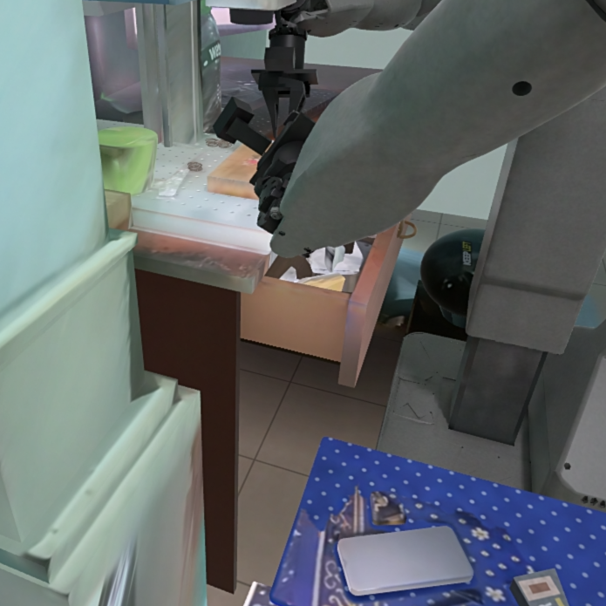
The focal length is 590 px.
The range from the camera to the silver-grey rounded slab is 74.3 cm.
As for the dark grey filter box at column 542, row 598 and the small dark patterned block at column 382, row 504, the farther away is the small dark patterned block.
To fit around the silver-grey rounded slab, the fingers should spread 7.4 cm.
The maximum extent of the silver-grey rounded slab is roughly 15.8 cm.
